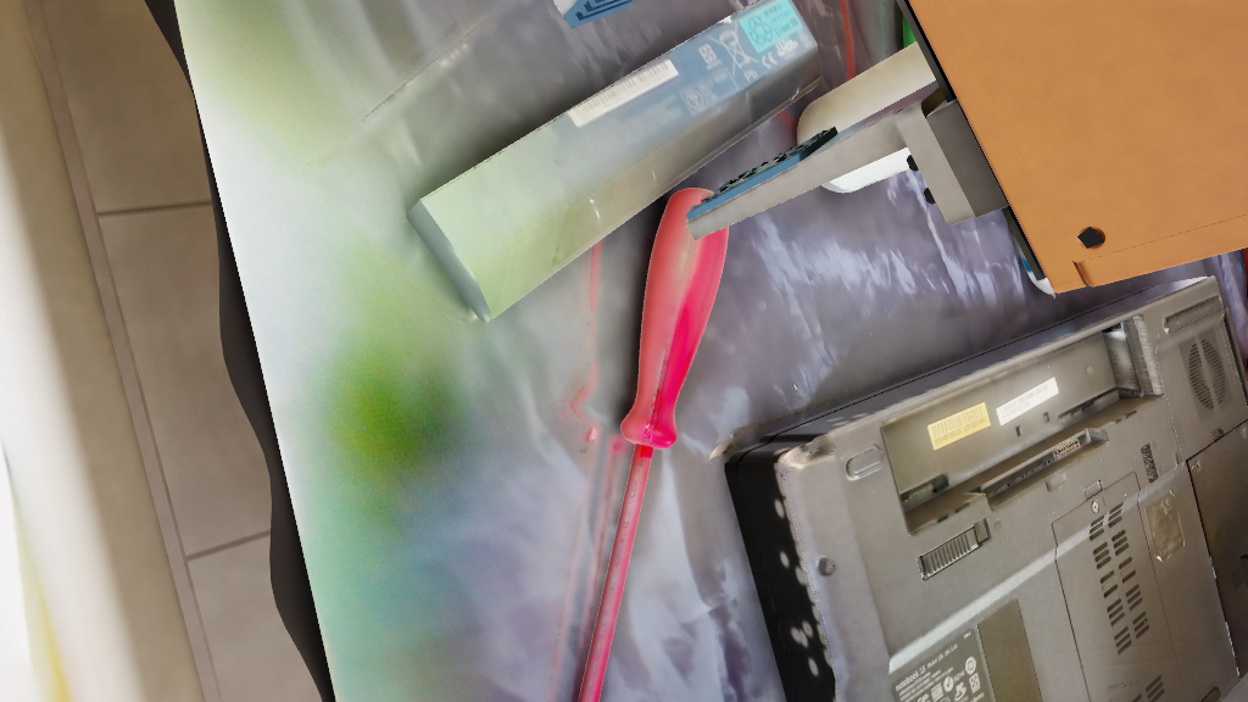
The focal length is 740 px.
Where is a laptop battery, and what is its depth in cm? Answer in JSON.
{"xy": [501, 227], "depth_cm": 24.9}
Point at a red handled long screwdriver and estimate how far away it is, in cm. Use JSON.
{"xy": [673, 266], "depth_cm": 27.9}
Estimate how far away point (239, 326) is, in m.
0.26
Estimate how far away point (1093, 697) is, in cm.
34.4
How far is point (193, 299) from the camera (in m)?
0.87
